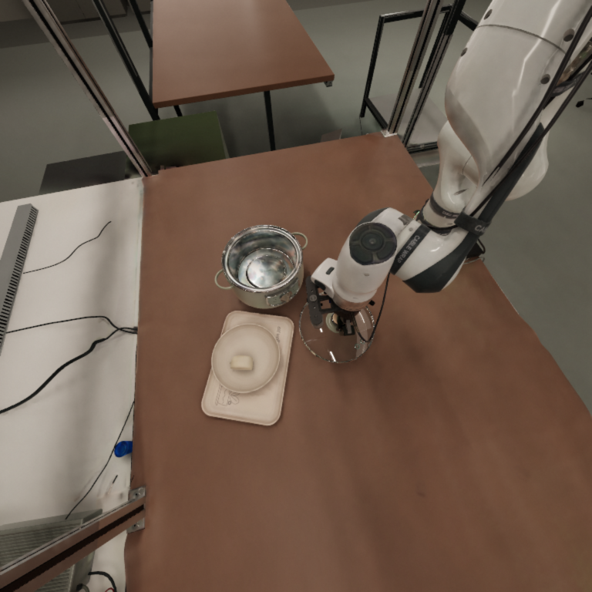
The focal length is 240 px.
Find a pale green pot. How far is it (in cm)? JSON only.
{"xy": [264, 253], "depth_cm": 82.5}
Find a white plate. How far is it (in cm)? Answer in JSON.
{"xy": [253, 337], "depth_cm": 73.8}
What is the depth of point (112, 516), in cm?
47.6
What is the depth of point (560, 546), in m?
0.530
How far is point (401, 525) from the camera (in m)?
0.549
